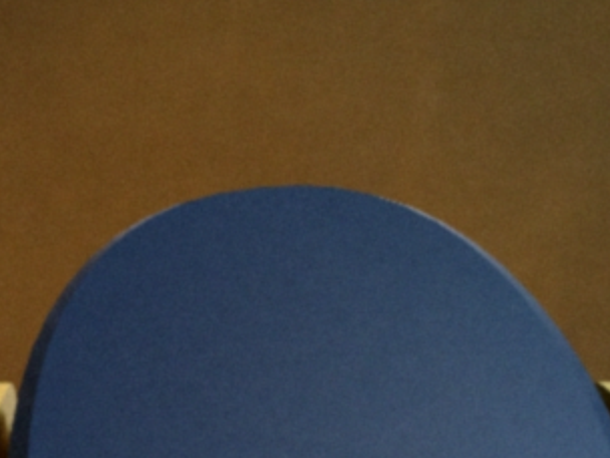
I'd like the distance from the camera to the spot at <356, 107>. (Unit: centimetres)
20.0 centimetres
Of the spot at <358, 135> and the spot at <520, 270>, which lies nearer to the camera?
The spot at <358, 135>
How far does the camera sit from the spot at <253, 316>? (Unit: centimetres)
7.8 centimetres
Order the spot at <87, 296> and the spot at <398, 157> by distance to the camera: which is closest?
The spot at <87, 296>
